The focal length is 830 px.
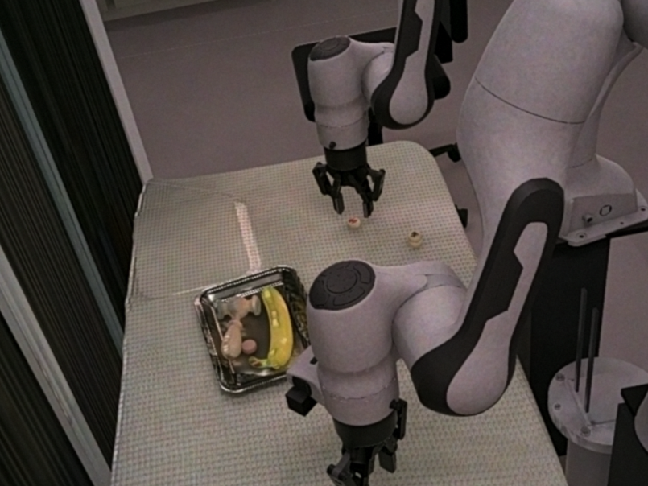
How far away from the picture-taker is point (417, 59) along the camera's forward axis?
4.182 feet

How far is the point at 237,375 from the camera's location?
4.321 feet

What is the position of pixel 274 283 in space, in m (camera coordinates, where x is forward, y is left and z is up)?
(1.474, 0.089, -0.073)

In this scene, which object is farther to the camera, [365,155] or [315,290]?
[365,155]

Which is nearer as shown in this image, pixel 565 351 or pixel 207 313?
pixel 207 313

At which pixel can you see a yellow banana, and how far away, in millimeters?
[280,320], 1352 millimeters

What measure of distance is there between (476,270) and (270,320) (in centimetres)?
65.9

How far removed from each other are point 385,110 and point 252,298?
38.4 centimetres

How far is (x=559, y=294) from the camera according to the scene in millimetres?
1545

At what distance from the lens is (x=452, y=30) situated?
2344 mm

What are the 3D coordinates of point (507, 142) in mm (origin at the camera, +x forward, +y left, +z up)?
(728, -161, 88)

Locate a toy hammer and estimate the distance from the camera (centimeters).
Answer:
(230,339), 133.5 centimeters

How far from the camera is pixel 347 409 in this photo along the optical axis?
0.895 m

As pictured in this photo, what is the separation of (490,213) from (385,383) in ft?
0.791

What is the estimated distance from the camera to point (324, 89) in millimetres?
1353

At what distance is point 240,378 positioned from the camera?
1.311 m

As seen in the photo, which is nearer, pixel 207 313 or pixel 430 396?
pixel 430 396

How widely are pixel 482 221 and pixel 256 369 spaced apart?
66.0 cm

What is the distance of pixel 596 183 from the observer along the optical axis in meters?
1.417
